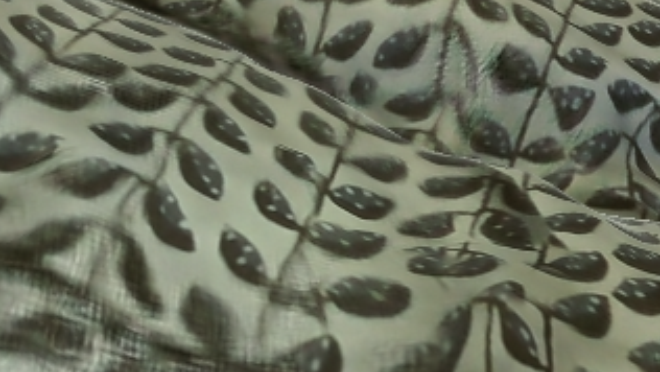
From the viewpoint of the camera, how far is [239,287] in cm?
25.2

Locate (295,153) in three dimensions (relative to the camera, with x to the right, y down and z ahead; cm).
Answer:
(-0.9, -0.9, 29.3)

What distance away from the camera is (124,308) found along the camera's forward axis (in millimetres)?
239

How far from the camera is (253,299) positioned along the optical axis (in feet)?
0.821

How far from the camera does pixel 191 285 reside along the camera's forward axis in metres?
0.249

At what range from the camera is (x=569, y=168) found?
1.144 feet

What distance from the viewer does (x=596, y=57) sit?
0.354m

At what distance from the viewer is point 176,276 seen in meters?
0.249

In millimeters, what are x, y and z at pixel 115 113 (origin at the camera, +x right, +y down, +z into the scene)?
(-55, -19, 280)

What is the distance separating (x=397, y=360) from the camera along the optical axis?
0.238 meters

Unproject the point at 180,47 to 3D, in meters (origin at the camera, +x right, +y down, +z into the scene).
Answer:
(-0.045, -0.043, 0.329)

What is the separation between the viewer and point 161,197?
26.4 cm
